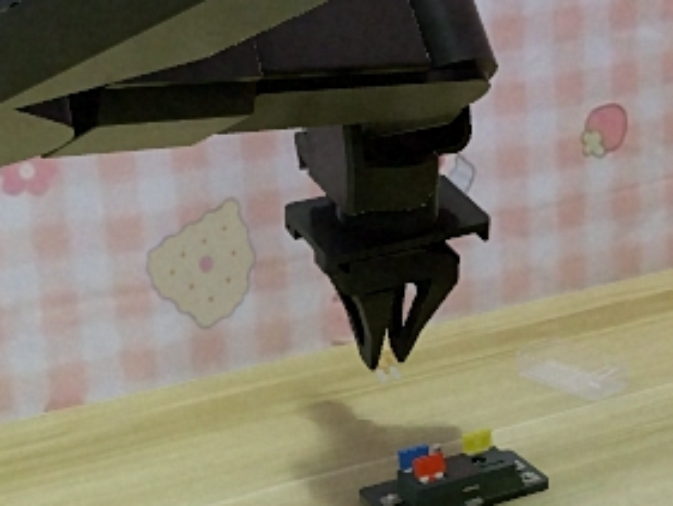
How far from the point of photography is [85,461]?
3.120ft

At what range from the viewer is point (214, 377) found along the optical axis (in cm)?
106.1

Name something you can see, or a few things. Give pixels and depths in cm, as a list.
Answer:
- clear plastic box (544, 356): 104.4 cm

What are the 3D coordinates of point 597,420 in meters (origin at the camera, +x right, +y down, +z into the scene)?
(0.160, 0.103, 0.951)

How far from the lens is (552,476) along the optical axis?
2.908 feet

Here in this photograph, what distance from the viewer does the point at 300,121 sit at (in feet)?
2.422

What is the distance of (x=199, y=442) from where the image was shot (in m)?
0.965

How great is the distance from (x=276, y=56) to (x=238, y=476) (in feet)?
1.036

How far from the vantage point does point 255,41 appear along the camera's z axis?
68.7 centimetres

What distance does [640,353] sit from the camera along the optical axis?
3.430ft

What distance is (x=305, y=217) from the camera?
87.3 centimetres

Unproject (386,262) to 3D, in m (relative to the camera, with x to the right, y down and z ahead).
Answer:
(0.028, 0.005, 0.853)
